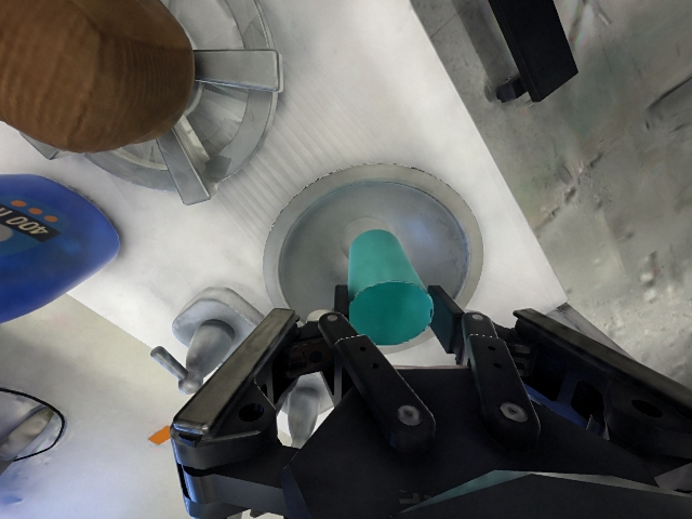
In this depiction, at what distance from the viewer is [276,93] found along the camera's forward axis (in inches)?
6.34

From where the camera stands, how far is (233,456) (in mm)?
67

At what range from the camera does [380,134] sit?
0.578 feet

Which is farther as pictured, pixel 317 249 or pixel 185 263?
pixel 317 249

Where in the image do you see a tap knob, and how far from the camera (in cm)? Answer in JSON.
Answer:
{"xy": [218, 335], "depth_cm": 20.5}

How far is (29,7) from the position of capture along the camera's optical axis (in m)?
0.073

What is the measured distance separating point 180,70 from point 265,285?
14.3cm

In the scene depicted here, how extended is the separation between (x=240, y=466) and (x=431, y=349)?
0.721ft

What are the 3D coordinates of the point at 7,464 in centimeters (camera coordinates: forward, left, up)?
(94.8, 111.9, -67.6)

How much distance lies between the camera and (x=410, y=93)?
0.167m

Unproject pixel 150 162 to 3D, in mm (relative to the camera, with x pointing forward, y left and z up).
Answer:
(176, 120, 59)

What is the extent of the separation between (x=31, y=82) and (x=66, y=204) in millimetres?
118

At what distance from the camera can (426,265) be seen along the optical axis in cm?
26.2

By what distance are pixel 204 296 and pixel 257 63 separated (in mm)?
154

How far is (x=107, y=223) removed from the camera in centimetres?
18.7

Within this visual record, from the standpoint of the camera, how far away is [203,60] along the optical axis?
135 millimetres

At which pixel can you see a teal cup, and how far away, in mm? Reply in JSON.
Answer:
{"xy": [400, 292], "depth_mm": 197}

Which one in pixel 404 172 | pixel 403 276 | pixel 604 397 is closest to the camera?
pixel 604 397

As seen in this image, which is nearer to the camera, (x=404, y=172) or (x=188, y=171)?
(x=188, y=171)
